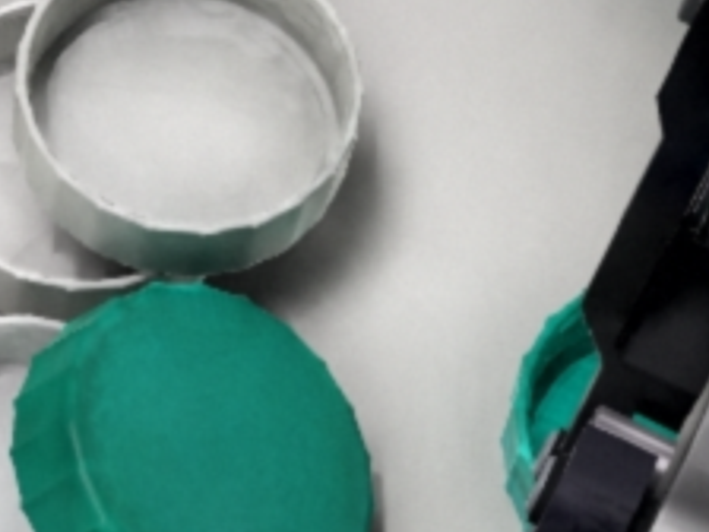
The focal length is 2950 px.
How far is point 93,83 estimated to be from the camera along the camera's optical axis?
344 mm

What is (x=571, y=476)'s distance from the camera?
0.736ft

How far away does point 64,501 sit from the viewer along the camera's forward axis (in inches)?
12.13

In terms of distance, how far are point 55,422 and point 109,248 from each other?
0.029 metres

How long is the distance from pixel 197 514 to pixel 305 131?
0.179 ft

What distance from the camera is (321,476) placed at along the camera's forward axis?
325 millimetres

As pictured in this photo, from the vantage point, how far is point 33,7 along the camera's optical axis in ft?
1.147

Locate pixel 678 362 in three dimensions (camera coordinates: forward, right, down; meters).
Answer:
(0.272, 0.030, 0.009)

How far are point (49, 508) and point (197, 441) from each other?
0.70 inches

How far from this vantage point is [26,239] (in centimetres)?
34.7

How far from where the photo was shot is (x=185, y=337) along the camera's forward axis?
32.2cm

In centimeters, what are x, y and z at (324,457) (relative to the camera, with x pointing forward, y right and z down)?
(32.7, -0.3, 2.1)

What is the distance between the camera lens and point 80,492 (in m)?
0.306
